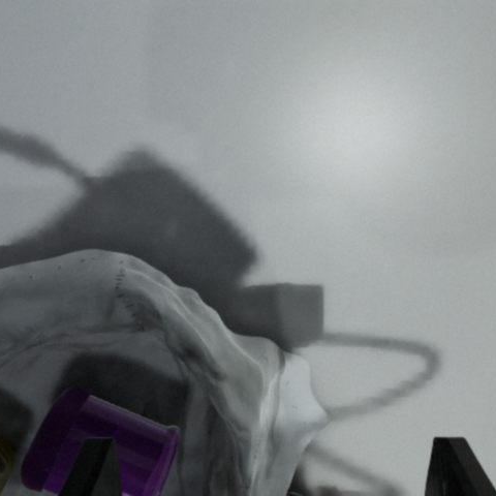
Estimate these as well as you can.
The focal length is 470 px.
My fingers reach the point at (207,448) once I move 2.7 centimetres to the left, 7.6 centimetres down and 7.7 centimetres forward.
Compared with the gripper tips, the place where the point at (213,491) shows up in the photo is lower.
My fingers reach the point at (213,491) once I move 2.3 centimetres to the left, 7.9 centimetres down and 5.5 centimetres forward.
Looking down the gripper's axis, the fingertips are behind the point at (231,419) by 3.2 centimetres.
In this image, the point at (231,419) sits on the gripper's left.
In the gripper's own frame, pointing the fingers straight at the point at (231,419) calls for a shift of 1.3 centimetres to the left and 2.0 centimetres down.
